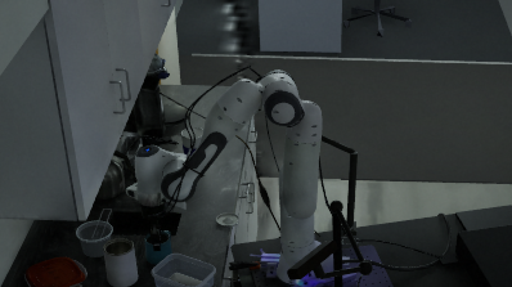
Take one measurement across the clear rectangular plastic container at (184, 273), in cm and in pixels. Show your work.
Physical size: about 19.2 cm
Edges: (154, 266), (212, 285)
Apparent size = sqrt((212 - 154)^2 + (285 - 266)^2) = 61 px
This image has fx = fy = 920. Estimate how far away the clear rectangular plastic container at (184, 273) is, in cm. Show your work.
Distance = focal length * physical size / apparent size = 920 * 19.2 / 61 = 289.6 cm
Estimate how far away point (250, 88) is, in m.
2.684
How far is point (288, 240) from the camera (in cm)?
299.2
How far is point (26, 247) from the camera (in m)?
2.917
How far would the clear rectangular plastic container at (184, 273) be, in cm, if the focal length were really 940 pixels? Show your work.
Distance = focal length * physical size / apparent size = 940 * 19.2 / 61 = 295.9 cm
